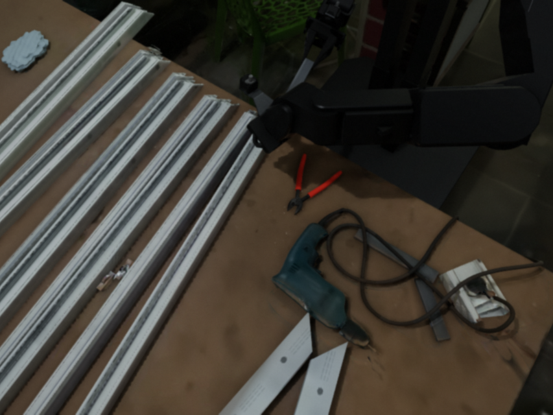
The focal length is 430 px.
**Question:** Does the long white profile @ (206, 231) lie beyond 90 inches of the camera? Return JSON.
**Answer:** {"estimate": false}

**Question:** How far away from the viewer does the green chair @ (251, 22) sit (inches)? A rough figure will do. Return JSON.
**Answer:** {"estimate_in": 59}

**Question:** Compare the point at (502, 67) with the point at (537, 272): which one is closer to the camera? Return JSON.
**Answer:** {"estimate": "point at (537, 272)"}

